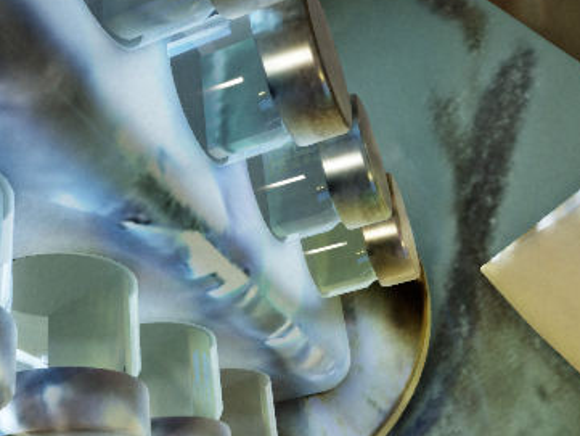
1. hey which is further back, the spot at pixel 315,41 or the spot at pixel 360,386
The spot at pixel 360,386
2. checking depth order, the spot at pixel 352,193 or the spot at pixel 354,293 nearer the camera?
The spot at pixel 352,193
3. What's the depth to the spot at pixel 264,55?
20 centimeters
4. Camera distance of the spot at pixel 23,29?
14 centimeters
5. What's the camera depth reading for the spot at pixel 190,153?
20 centimeters
6. Roughly how far is the spot at pixel 315,41 from the spot at pixel 352,193 in the actual scene?
7 centimeters
